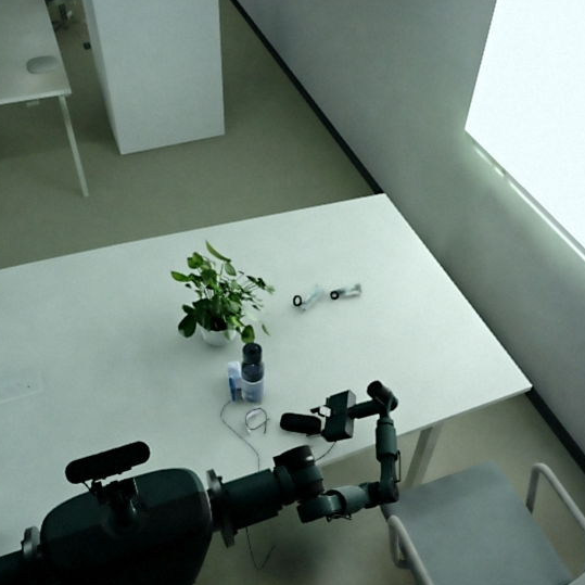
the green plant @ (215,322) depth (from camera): 212 cm
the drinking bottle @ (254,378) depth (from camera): 202 cm
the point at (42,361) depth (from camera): 221 cm
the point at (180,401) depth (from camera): 212 cm
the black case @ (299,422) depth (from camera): 204 cm
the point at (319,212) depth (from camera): 279 cm
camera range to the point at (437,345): 231 cm
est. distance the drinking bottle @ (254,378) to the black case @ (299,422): 20 cm
